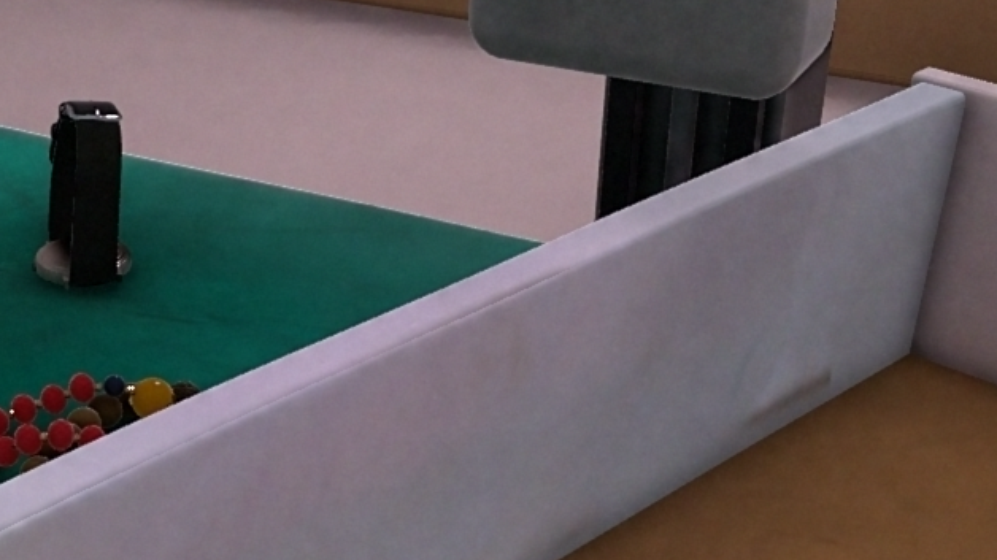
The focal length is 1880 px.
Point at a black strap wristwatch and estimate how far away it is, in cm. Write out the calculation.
Pixel: (80, 170)
Opposite edges: (81, 99), (81, 286)
Size in the image = 286 - 99 = 187 px
Actual size ≈ 7.3 cm
Depth = focal length · actual size / size in the image = 1880 · 7.3 / 187 = 73.4 cm
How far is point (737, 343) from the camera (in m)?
0.592
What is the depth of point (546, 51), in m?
0.932
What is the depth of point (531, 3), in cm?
92.4
